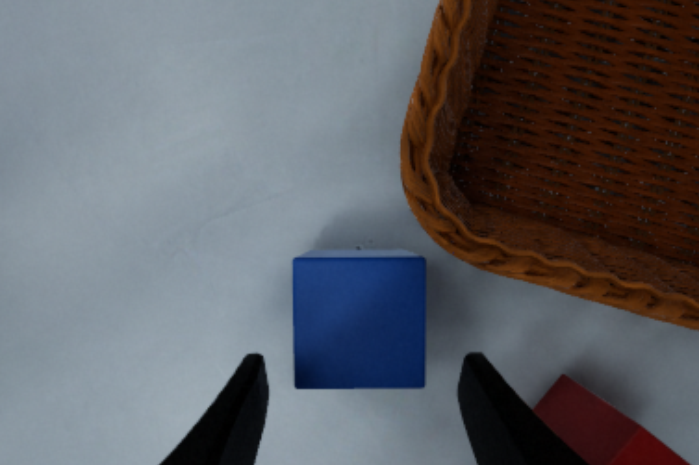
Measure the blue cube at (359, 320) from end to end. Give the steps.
True size ≈ 5.1 cm
Endpoints: (359, 250), (359, 388)
Size in the image = 388 - 250 = 138 px
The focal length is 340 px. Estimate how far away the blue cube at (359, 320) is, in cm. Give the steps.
Distance from the camera = focal length · true size / size in the image = 340 · 5.1 / 138 = 12.6 cm
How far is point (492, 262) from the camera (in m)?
0.112
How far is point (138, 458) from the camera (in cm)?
17.8
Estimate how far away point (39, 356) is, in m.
0.175
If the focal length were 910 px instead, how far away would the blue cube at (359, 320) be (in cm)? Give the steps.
Distance from the camera = focal length · true size / size in the image = 910 · 5.1 / 138 = 33.6 cm
